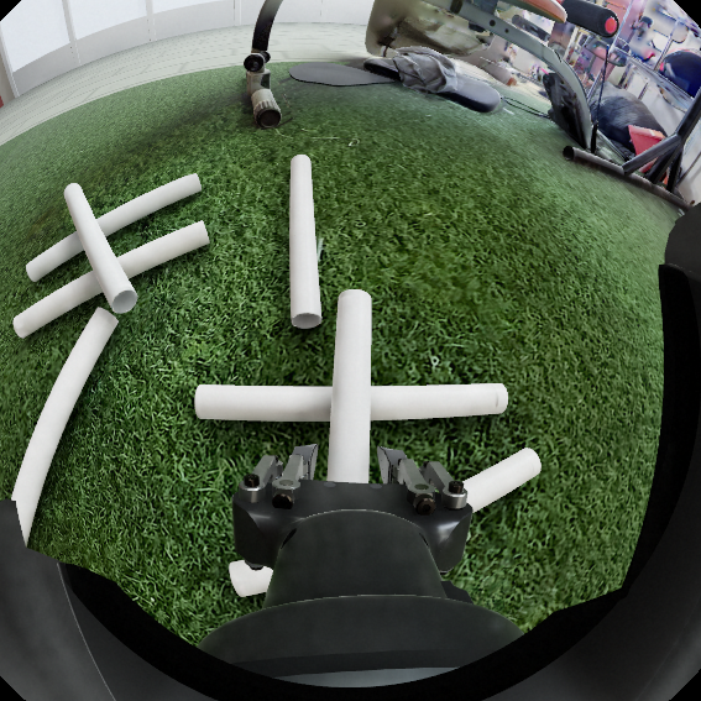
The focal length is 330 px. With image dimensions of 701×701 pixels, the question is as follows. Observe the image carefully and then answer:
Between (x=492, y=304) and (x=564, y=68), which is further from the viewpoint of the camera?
(x=564, y=68)

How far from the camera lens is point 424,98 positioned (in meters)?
0.73

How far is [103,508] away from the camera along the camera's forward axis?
217mm

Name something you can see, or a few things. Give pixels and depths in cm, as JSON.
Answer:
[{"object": "white tube", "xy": [349, 357], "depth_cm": 25.0}, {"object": "exercise bench", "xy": [558, 87], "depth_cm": 67.5}]

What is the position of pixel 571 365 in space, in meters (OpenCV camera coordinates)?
(0.276, 0.019, 0.346)

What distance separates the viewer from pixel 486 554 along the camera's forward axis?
0.24 meters

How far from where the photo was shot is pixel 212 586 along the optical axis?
0.672 ft

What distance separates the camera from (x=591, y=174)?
0.69 m

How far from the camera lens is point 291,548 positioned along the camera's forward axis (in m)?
0.08

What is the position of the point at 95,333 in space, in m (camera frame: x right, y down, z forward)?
(-0.257, -0.017, 0.263)

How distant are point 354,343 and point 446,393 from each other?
95 mm

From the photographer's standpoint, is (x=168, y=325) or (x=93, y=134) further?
(x=93, y=134)

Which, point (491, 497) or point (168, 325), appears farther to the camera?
point (168, 325)

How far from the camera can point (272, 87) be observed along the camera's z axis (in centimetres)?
65.1

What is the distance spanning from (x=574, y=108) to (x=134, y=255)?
128.6cm

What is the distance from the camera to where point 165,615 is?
0.600ft

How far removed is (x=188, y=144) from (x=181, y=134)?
0.07 m

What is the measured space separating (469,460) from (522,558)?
4.57 inches
